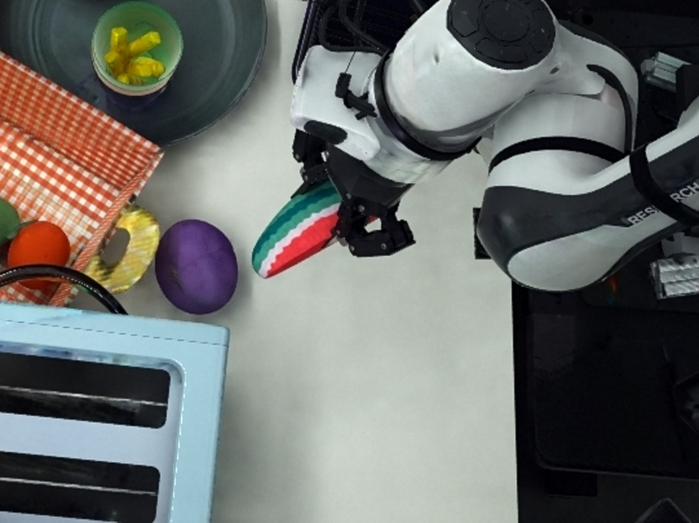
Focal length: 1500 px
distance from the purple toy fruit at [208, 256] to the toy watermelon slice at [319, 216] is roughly 12 centimeters
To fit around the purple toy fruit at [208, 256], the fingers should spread 7 centimeters.
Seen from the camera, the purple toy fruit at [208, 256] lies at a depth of 130 centimeters.
